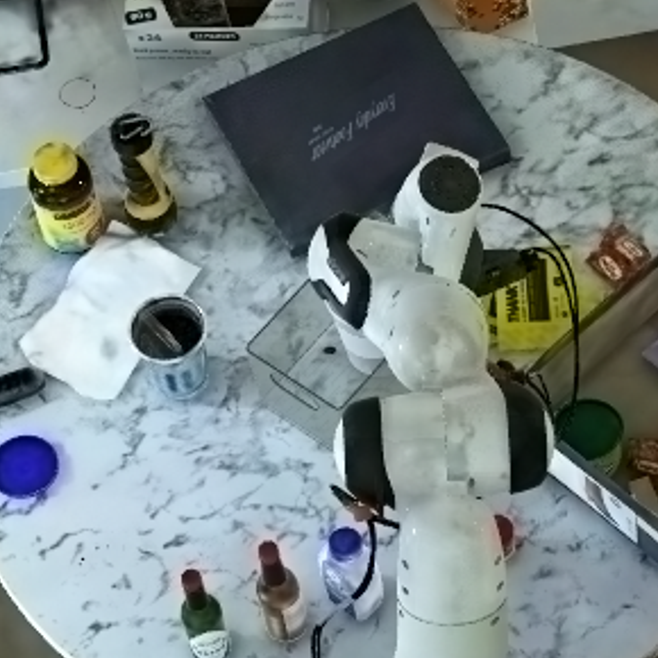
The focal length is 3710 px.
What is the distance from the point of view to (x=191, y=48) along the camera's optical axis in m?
4.93

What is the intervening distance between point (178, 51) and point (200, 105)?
0.473 ft

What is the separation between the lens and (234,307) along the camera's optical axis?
465.4 cm

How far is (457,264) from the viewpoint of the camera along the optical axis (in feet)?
13.22

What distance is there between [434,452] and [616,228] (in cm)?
105.0

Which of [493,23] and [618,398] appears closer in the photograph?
[618,398]

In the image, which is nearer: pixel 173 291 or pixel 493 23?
pixel 173 291

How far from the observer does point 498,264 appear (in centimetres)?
418.3

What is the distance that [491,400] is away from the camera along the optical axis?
3688 millimetres

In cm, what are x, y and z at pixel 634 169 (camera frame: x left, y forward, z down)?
(-38.7, 470.1, -20.3)

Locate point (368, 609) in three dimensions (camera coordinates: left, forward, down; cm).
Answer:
(-4.7, 437.8, 33.1)

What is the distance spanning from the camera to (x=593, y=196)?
4686 millimetres

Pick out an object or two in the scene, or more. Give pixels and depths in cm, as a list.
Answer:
- white napkin (91,309): 467.2 cm
- supplement bottle (69,216): 464.4 cm

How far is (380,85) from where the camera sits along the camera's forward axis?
188.11 inches

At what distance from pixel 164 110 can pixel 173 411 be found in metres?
0.46

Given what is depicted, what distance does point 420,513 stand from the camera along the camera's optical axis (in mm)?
3652

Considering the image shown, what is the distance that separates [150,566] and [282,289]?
0.42m
